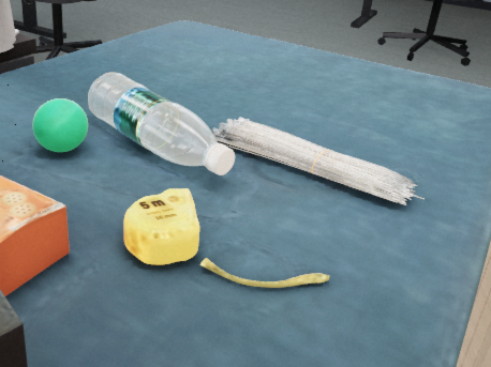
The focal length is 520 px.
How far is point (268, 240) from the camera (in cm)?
48.9
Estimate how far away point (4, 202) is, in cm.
42.8
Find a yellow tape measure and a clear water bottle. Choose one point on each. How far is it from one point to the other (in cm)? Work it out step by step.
Yellow tape measure: at (164, 225), depth: about 44.1 cm
Clear water bottle: at (169, 130), depth: about 57.2 cm
Offset across the image: about 7.7 cm
Depth offset = 57.2 - 44.1 = 13.1 cm
Total distance = sqrt(offset across the image^2 + depth offset^2) = sqrt(7.7^2 + 13.1^2) = 15.2 cm
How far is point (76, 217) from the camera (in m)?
0.502
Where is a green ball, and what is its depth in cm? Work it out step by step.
Position in the image: (57, 131)
Opposite edges: (32, 125), (87, 125)
Size in the image = 87 - 32 = 55 px
Physical size: about 6.1 cm
Depth = focal length * physical size / size in the image = 520 * 6.1 / 55 = 57.7 cm
